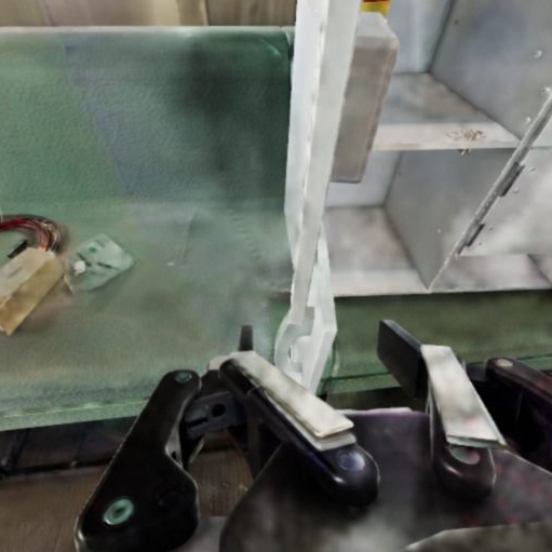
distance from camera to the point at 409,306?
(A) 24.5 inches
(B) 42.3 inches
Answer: (A)
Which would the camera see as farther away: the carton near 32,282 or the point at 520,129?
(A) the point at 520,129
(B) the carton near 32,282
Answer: (B)
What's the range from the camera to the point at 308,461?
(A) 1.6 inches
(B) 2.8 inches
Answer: (B)
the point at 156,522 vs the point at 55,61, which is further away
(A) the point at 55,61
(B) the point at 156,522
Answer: (A)
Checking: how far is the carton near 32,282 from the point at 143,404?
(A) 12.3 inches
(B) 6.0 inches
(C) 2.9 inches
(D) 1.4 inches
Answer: (A)
